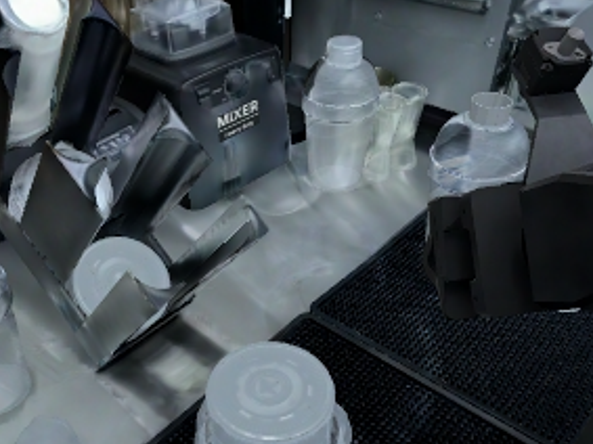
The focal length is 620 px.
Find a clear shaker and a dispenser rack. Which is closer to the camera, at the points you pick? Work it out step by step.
Clear shaker: at (340, 128), depth ≈ 76.8 cm
Dispenser rack: at (162, 149), depth ≈ 50.3 cm
Depths: 50.3 < 76.8
Closer: dispenser rack
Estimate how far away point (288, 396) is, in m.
0.462
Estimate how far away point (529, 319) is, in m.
0.638
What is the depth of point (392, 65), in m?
0.912
